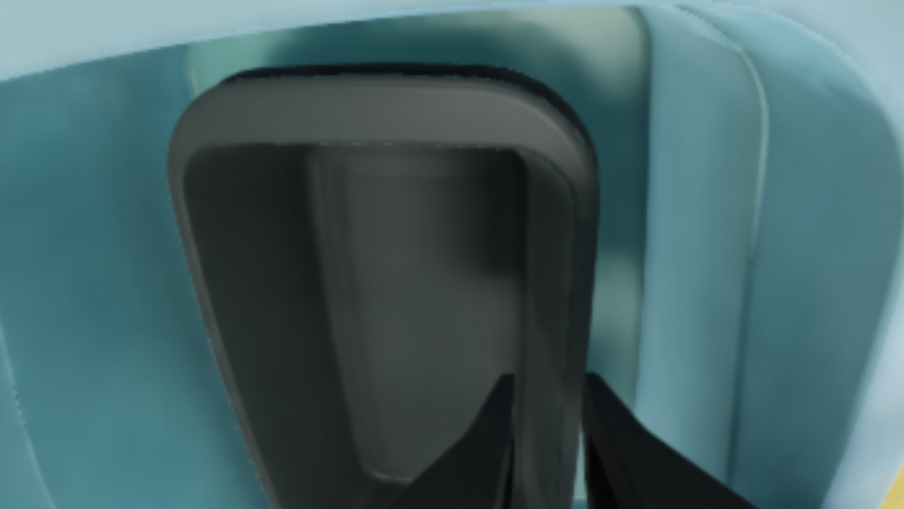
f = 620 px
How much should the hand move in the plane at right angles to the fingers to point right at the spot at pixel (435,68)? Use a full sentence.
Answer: To center the spot at pixel (435,68) on the tool axis, the gripper moves 2.9 cm left and 6.6 cm up.
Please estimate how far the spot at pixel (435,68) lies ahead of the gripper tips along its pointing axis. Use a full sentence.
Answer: The axial distance from the jaws to the spot at pixel (435,68) is 4.8 cm.
